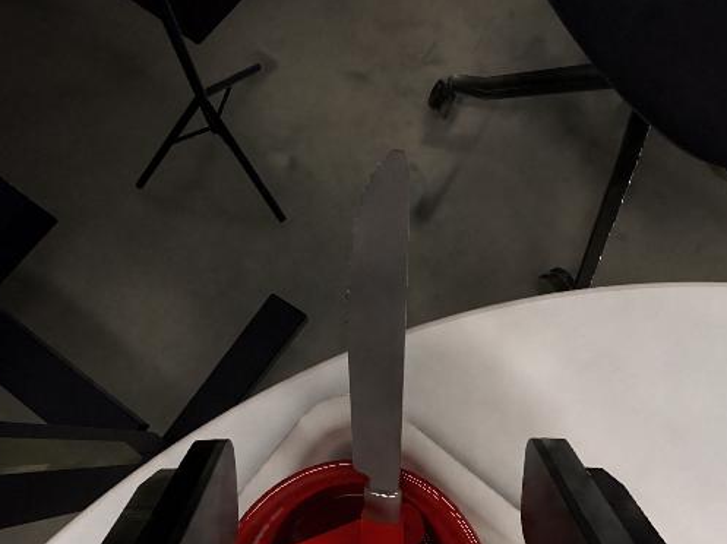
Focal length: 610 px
Which lies at a shorter distance from the camera: the surface at (x=255, y=505) or the knife near (x=373, y=246)? Answer: knife near (x=373, y=246)
What distance is the surface at (x=660, y=326) from the camera at? Give it in centimetres. Number only. Answer: 29.4
depth of the surface at (x=202, y=367)
Give it in centimetres. Number only. Answer: 102.0
Tell me the distance from the viewpoint to the surface at (x=151, y=73). Give it in centimetres. Number only. Answer: 118.6
